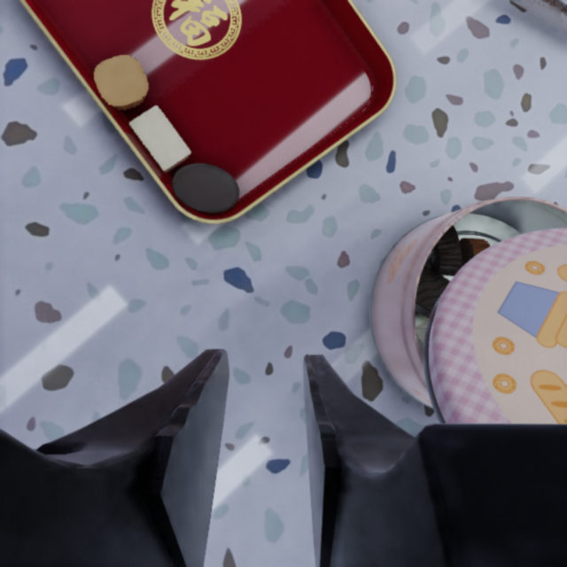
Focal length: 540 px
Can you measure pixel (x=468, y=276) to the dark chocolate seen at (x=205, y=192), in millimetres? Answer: 171 mm
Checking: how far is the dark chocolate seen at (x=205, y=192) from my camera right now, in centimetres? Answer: 32.2 cm
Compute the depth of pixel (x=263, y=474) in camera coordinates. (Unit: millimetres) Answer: 338 mm
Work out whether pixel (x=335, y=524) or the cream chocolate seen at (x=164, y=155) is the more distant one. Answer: The cream chocolate seen at (x=164, y=155)
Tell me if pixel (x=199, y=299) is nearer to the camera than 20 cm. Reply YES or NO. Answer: NO
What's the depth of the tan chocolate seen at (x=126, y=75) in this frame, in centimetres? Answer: 31.0 cm
